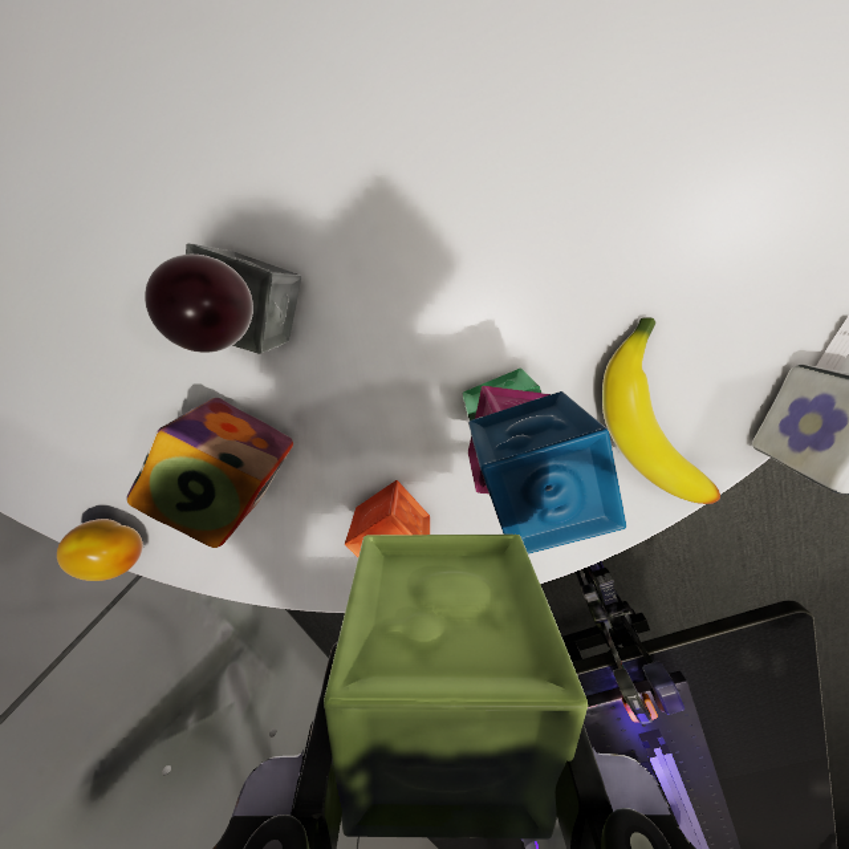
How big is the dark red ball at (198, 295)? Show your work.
Physical size ≈ 5.2 cm
Opposite edges: (198, 254), (198, 352)
Size in pixels = 352 − 254 = 98 px
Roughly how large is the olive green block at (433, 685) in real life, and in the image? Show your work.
Physical size ≈ 5.3 cm
Opposite edges: (327, 684), (582, 687)
Size in pixels = √((582 − 327)² + (687 − 684)²) = 255 px
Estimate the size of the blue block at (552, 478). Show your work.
Physical size ≈ 7.4 cm
Opposite edges: (531, 400), (570, 543)
Size in pixels = √((570 − 531)² + (543 − 400)²) = 148 px
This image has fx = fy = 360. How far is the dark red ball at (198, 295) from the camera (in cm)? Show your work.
Distance from the camera = focal length × physical size ÷ size in pixels = 360 × 5.2 ÷ 98 = 19.1 cm
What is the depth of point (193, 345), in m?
0.197
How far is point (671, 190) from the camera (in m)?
0.250
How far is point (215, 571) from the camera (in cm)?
38.7
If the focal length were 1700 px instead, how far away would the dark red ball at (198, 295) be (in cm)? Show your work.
Distance from the camera = focal length × physical size ÷ size in pixels = 1700 × 5.2 ÷ 98 = 90.2 cm
